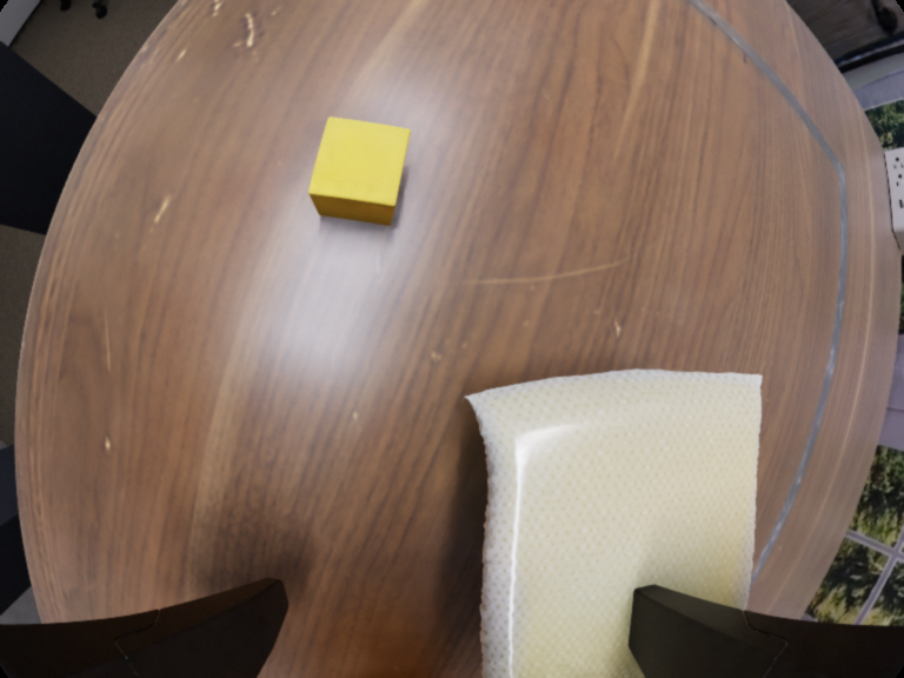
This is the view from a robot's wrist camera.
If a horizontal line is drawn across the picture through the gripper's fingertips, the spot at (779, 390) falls above it.
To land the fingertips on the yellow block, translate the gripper 28 millimeters left, 117 millimeters up and 25 millimeters forward.
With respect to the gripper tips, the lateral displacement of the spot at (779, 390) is 202 millimeters right.
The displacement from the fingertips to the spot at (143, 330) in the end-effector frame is 110 millimeters left, 66 millimeters up and 32 millimeters forward.
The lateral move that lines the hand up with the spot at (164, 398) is 103 millimeters left.
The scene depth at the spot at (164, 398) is 110 millimeters.
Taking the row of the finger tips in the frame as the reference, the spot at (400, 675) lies below it.
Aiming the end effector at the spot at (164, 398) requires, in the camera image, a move up.
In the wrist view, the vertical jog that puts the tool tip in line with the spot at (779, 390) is 26 millimeters up.
